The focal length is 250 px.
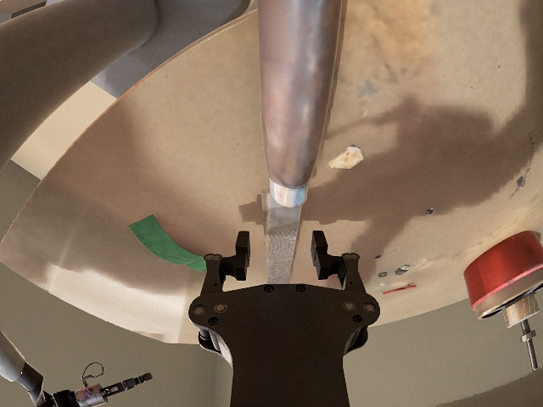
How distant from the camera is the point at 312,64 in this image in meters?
0.08

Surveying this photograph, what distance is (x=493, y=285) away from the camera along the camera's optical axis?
0.23 meters

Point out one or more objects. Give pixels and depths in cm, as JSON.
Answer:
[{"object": "red cylindrical housing", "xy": [507, 270], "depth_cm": 21.7}, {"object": "spoked wheel", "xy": [519, 308], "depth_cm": 20.4}, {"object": "flat metal file", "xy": [290, 26], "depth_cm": 6.8}, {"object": "green sandpaper strip", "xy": [150, 229], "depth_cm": 19.8}]

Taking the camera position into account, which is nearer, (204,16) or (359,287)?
(359,287)

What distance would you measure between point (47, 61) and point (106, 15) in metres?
0.17

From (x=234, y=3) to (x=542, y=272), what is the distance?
73.5 cm

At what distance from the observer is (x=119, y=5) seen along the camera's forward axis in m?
0.30

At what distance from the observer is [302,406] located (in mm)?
68

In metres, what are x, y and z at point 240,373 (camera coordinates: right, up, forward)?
(-0.012, -0.064, 0.080)

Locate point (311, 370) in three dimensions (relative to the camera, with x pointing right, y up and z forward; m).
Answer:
(0.015, -0.063, 0.081)

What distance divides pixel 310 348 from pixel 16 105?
335mm

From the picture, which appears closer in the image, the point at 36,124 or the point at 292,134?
the point at 292,134

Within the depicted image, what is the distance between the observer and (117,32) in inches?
12.40

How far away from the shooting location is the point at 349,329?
0.10 meters

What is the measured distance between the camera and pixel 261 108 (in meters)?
0.10

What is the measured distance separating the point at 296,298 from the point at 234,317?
1.21 inches

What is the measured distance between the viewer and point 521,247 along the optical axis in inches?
8.49

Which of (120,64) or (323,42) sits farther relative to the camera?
(120,64)
